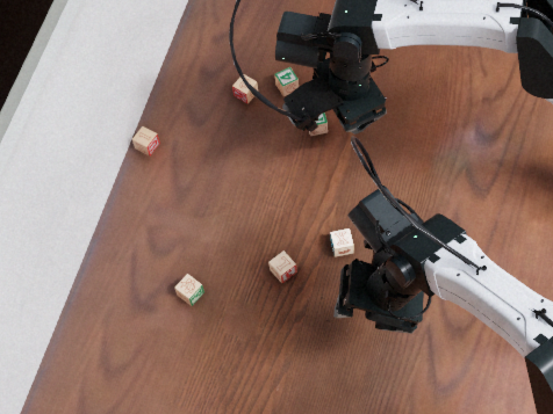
depth reading for the white block seen at (339, 237) = 1.57 meters
camera proximity the green topped block seen at (286, 78) vs the point at (345, 8) = the point at (345, 8)
closer one (the point at (381, 252), the point at (532, 209)) = the point at (381, 252)
3D distance between the white block seen at (339, 237) and the point at (80, 85) = 0.44 meters
depth reading for the point at (42, 261) = 1.46 meters
sensor-to-point at (336, 234) distance = 1.58 meters
depth to the point at (80, 85) = 1.46 meters
range the green topped block seen at (286, 78) to the point at (203, 268) = 0.35 meters
